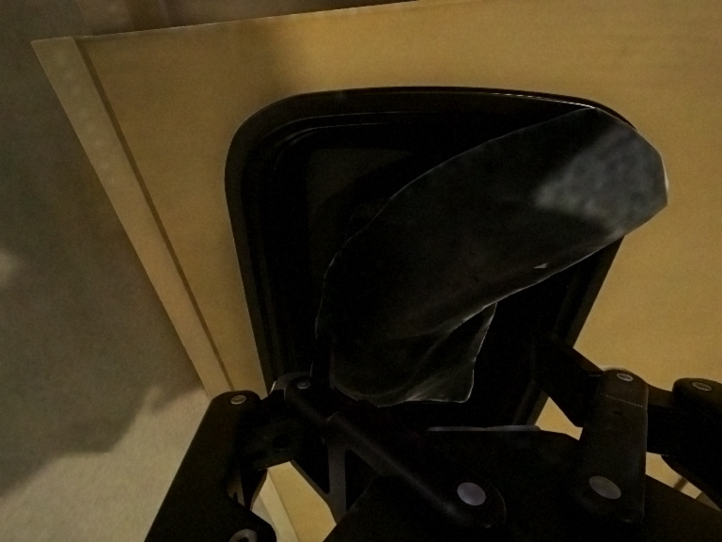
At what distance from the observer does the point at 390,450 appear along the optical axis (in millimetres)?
74

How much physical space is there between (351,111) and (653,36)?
12.0 cm

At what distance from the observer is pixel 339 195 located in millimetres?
172

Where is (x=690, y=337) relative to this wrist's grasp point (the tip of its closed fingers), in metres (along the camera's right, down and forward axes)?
(0.167, 0.008, 0.046)

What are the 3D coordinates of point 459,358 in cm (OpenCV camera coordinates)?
(5.4, 4.9, 19.5)

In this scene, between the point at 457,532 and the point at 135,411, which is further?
the point at 135,411

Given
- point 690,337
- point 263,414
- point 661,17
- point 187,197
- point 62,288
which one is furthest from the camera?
point 62,288

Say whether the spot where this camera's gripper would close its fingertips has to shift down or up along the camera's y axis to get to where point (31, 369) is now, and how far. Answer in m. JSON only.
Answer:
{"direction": "down", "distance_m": 0.031}

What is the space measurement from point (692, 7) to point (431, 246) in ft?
0.422

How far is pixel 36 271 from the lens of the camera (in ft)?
0.759

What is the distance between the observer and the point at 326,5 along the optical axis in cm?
16.1

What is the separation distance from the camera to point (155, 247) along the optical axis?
190 millimetres

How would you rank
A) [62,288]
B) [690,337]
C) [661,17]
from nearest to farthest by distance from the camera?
[661,17], [690,337], [62,288]

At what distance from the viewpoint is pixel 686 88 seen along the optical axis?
14.1 centimetres

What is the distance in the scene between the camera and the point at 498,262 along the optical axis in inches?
4.76

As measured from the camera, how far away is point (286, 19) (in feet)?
0.443

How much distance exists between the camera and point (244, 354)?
9.45 inches

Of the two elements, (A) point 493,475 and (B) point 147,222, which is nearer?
(A) point 493,475

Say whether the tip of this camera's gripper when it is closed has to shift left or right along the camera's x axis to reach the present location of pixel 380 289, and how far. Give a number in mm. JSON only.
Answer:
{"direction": "left", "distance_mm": 24}

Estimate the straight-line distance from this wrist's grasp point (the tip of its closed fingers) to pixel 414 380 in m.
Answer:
0.026

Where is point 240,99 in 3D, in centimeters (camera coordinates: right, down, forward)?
(-5.2, -7.4, 15.1)

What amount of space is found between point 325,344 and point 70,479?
0.259 m

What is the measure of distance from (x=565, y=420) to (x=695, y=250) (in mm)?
148

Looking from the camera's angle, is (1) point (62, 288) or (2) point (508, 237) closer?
(2) point (508, 237)

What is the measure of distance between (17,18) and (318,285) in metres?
0.253

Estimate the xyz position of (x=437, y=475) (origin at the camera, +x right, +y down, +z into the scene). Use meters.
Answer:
(0.015, 0.039, 0.068)

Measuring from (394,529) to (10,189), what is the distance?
28.5cm
